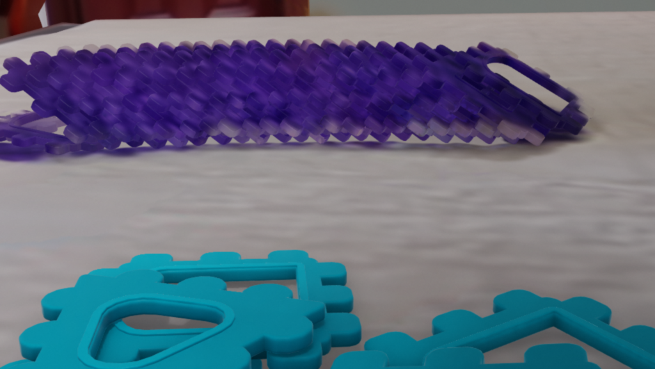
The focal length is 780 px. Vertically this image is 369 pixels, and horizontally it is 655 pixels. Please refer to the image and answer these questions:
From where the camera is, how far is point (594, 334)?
0.141 metres

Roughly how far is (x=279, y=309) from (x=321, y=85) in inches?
6.14

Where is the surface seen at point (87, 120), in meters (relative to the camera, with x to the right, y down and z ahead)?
(-0.087, -0.023, 0.280)

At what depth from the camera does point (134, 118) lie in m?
0.279

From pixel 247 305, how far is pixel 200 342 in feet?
0.051

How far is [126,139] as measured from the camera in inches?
10.70

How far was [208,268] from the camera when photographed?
169 mm

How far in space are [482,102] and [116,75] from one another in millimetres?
131

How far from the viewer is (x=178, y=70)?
0.280m

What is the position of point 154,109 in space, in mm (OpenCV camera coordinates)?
(-62, -27, 278)

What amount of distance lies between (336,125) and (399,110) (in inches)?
0.91

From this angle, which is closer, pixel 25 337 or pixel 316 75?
pixel 25 337

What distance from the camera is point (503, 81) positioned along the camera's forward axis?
0.287 metres

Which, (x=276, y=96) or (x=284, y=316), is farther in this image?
(x=276, y=96)

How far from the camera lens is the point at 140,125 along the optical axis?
27.3 centimetres

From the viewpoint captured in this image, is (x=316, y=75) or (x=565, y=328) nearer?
(x=565, y=328)

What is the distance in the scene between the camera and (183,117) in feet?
0.920
